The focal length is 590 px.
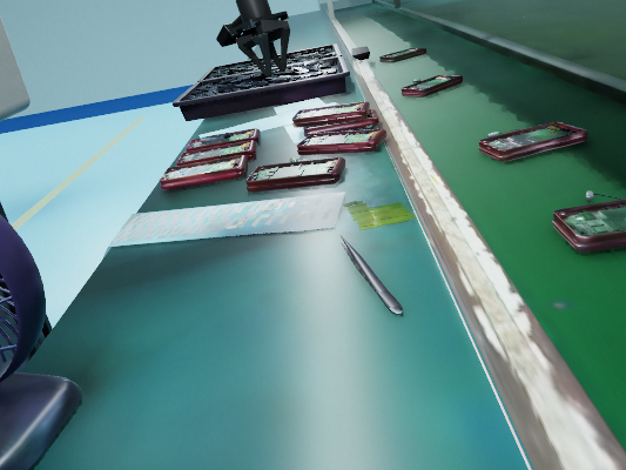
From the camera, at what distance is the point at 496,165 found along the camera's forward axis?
0.66 metres

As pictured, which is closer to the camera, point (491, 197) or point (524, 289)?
point (524, 289)

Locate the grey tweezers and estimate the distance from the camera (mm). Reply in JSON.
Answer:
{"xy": [398, 309], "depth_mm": 386}

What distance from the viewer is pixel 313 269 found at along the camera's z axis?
466mm

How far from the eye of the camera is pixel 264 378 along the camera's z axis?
1.140ft

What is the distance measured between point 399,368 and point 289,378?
0.06 meters

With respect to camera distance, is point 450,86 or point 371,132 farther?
point 450,86

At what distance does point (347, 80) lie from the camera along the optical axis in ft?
4.06

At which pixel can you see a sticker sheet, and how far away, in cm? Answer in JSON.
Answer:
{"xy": [170, 225], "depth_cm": 61.0}

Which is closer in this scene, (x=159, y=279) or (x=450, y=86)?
(x=159, y=279)

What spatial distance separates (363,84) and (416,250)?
30.50 inches

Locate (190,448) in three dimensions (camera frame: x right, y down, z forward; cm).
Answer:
(-6.4, 11.1, 30.4)

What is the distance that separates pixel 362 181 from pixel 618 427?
0.39 meters

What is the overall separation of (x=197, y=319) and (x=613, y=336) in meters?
0.27

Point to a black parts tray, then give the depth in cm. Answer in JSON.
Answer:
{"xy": [201, 94], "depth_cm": 119.7}

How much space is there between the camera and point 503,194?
0.58 meters

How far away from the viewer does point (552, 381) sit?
30.1 centimetres

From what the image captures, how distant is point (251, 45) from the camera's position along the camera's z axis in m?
1.09

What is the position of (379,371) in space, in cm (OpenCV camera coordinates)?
(3.8, 7.8, 33.5)

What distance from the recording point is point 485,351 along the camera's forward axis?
33.8 cm
